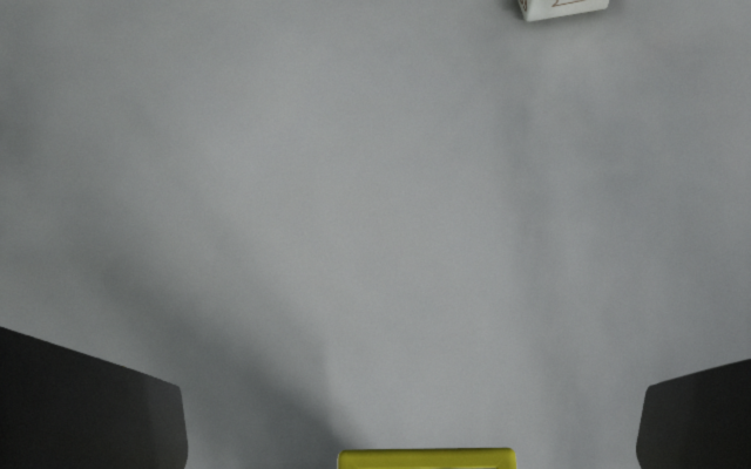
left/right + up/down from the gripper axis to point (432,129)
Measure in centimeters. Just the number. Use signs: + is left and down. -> [-1.3, 2.1]
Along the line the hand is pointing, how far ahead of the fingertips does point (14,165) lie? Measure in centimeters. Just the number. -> 15.8
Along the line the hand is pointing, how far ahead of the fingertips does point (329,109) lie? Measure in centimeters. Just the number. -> 17.6
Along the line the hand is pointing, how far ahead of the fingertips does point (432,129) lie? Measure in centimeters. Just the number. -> 17.0
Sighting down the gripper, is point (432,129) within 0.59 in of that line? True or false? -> false
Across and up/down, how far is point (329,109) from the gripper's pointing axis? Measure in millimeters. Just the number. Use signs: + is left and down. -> [20, 16]
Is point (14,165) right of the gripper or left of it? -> left
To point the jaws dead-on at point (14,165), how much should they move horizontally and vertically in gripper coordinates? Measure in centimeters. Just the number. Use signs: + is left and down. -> [11.9, 2.9]
